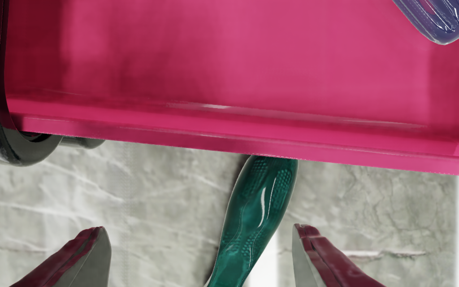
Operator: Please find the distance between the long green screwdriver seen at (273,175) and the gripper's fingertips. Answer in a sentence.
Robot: The gap from the gripper tips to the long green screwdriver seen at (273,175) is around 10.4 centimetres.
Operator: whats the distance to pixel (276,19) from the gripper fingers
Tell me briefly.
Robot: Pixel (276,19) lies roughly 8.4 centimetres from the fingertips.
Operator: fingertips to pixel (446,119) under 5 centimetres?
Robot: no
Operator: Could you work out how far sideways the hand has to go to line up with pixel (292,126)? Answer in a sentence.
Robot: In the left-right direction, pixel (292,126) is displaced from the claw by 3.3 centimetres right.
